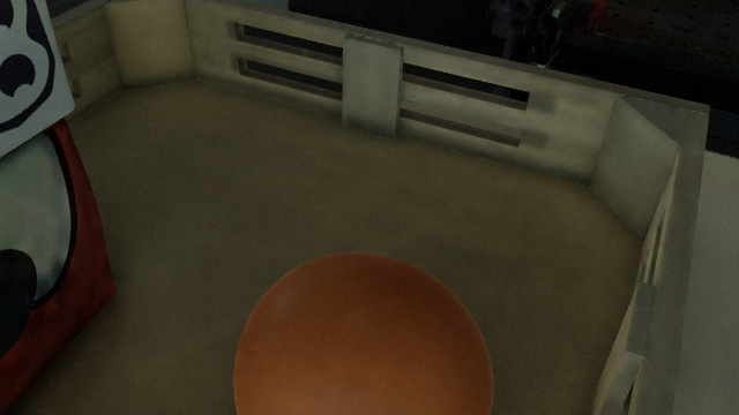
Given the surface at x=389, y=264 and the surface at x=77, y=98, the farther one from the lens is the surface at x=77, y=98.
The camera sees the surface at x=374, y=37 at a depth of 0.328 m.
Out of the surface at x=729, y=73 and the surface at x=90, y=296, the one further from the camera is the surface at x=729, y=73.
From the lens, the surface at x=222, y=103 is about 0.373 m away.
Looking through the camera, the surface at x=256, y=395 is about 0.167 m away.
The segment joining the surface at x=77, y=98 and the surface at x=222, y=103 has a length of 0.073 m.
